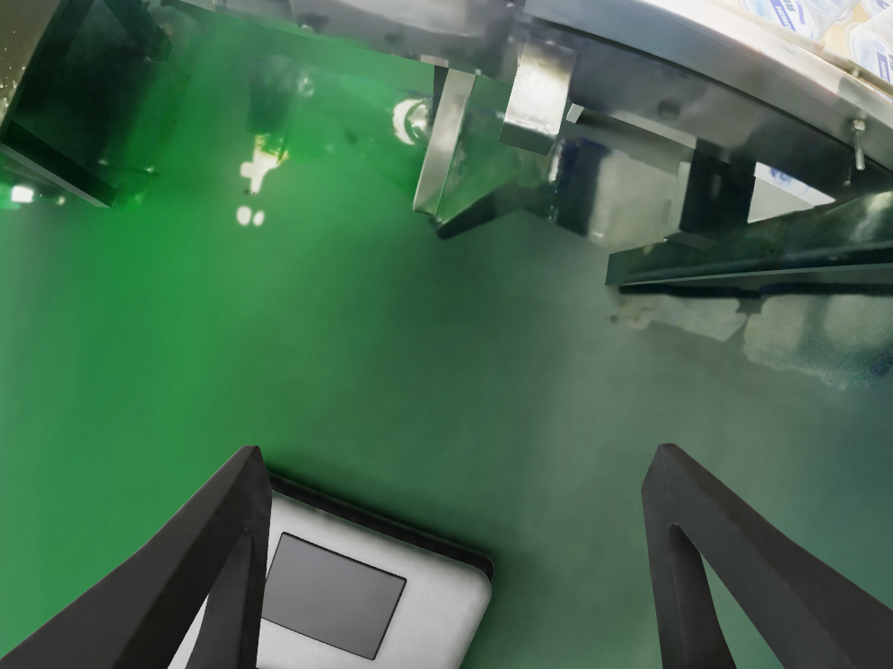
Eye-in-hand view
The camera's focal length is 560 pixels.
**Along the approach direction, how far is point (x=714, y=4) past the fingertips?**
22.3 cm.

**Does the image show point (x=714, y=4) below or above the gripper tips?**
Above.

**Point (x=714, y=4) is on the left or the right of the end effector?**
Right.

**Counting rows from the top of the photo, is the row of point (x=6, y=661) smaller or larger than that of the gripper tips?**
Larger.

